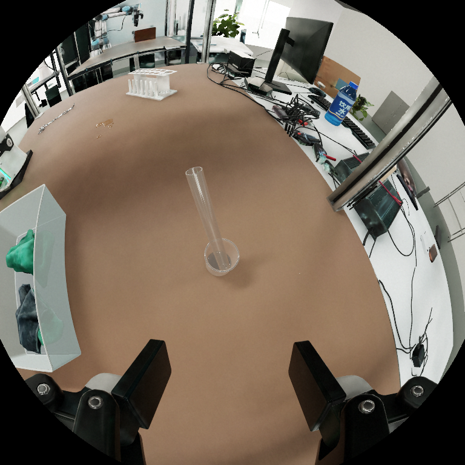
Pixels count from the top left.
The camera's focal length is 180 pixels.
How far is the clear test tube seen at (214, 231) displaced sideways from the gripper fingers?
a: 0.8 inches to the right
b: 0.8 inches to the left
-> b: 0.8 inches to the left
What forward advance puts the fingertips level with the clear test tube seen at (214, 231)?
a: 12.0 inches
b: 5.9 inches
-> b: 5.9 inches
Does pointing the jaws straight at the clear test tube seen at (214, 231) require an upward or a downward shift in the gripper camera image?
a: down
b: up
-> b: up
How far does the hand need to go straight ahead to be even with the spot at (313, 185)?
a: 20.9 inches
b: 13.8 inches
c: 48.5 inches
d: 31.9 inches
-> b: 13.8 inches
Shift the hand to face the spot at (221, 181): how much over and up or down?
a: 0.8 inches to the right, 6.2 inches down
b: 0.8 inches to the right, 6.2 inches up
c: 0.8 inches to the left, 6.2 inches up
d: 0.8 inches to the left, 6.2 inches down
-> c: 0.8 inches to the left, 6.2 inches up
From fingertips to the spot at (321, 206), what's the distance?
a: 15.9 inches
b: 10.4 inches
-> a: 15.9 inches
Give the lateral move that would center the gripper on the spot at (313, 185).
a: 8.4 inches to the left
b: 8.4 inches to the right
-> b: 8.4 inches to the right
